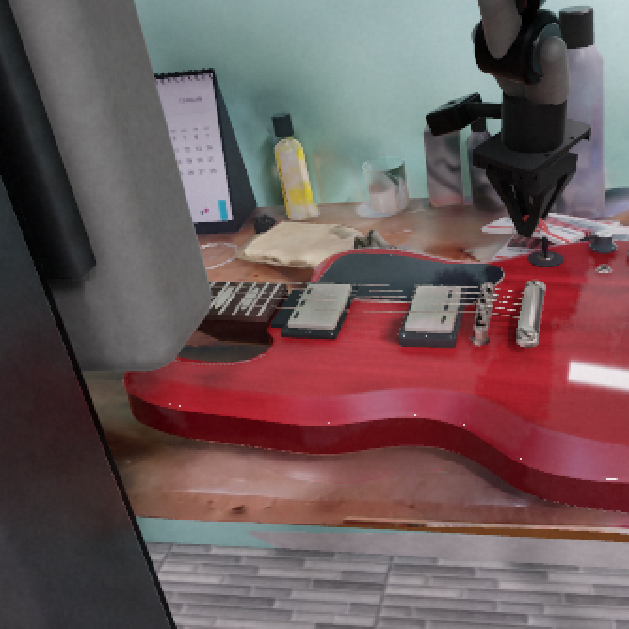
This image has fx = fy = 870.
The grey carton at (x=449, y=179) lies at roughly 39.6 inches from the camera.
Seen from the camera, the clear cup at (x=394, y=177) lies at a depth of 39.9 inches.
The yellow bottle at (x=290, y=189) sits 41.0 inches from the camera.
Out of the spot at (x=219, y=403) and the spot at (x=23, y=609), closest to the camera is the spot at (x=23, y=609).
The distance from the camera to the spot at (x=130, y=153) is 19.3 inches.
The direct distance between the spot at (x=70, y=64) and the grey carton at (x=449, y=179) works out to 24.5 inches.
The yellow bottle at (x=290, y=189) lies at a distance from the spot at (x=27, y=622) of about 26.4 inches.
